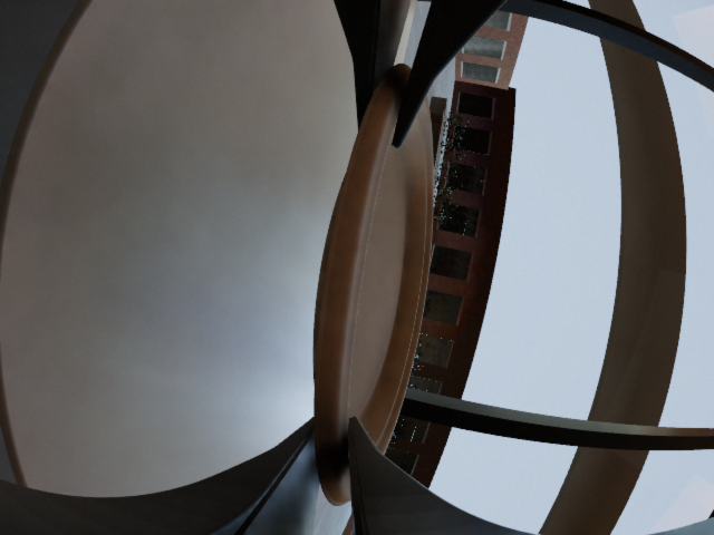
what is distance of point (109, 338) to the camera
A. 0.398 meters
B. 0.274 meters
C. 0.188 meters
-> C. 0.188 meters
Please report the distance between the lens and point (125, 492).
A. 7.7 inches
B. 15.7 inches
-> A. 7.7 inches
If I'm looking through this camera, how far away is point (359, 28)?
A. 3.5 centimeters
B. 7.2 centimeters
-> B. 7.2 centimeters
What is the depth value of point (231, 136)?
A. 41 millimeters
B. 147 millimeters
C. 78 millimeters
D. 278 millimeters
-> D. 278 millimeters
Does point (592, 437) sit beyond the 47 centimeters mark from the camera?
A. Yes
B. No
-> A. Yes
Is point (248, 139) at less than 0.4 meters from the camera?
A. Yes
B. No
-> A. Yes
